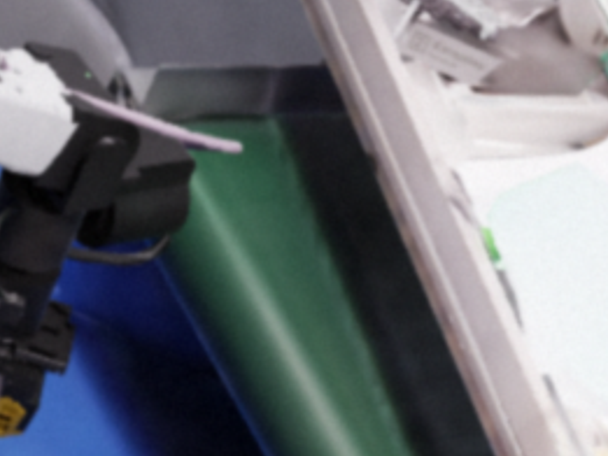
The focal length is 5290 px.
Prompt: Depth estimate for the point at (238,47), please. I need it in m.
Response: approx. 3.93 metres

Prompt: Measure the point at (331,131) to the point at (585,382), straight line. I need it in m.
Response: approx. 0.44 metres

Prompt: What's the depth to the point at (248,350)? I need it in m.
Response: approx. 3.32 metres

Prompt: Need depth of the point at (585,382) from the camera. I need it in m.
Response: approx. 3.09 metres

Prompt: How far back from the lens is the point at (320,105)? I need it in m.
Response: approx. 3.49 metres

Prompt: Depth to the point at (331,131), please. I need it in m.
Response: approx. 3.48 metres

